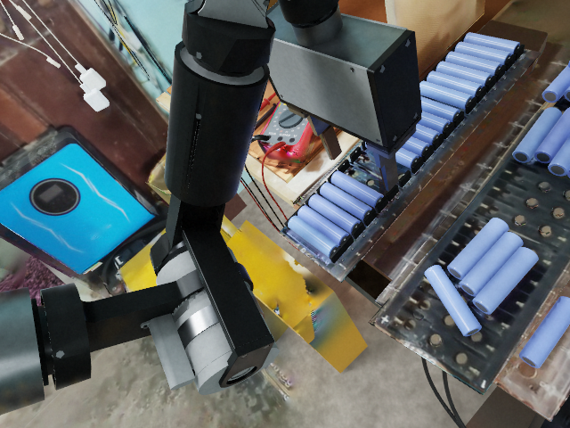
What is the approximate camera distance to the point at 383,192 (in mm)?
452

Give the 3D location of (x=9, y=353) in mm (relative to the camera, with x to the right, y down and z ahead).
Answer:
(-180, 91, 251)

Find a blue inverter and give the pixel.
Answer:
(40, 196)

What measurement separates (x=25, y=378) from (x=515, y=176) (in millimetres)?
474

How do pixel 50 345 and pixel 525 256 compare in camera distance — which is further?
pixel 525 256

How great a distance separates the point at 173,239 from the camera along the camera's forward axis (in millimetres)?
355

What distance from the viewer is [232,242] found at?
2.968 feet

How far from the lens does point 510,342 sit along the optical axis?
33.4 cm

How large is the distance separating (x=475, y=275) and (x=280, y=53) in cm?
26.4

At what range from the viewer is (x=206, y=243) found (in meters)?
0.348

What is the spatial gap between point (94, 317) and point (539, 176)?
0.446m

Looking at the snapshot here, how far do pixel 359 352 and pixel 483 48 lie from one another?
849mm

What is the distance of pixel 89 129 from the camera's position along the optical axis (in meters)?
1.078

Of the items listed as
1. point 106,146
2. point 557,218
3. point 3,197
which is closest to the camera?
point 557,218

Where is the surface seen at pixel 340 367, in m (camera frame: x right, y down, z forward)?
(0.154, 0.424, 1.064)

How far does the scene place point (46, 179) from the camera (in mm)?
1018

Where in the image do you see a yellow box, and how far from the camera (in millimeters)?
[286, 300], 789 millimeters

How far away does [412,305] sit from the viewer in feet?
1.242

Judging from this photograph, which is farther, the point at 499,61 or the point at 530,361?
the point at 499,61
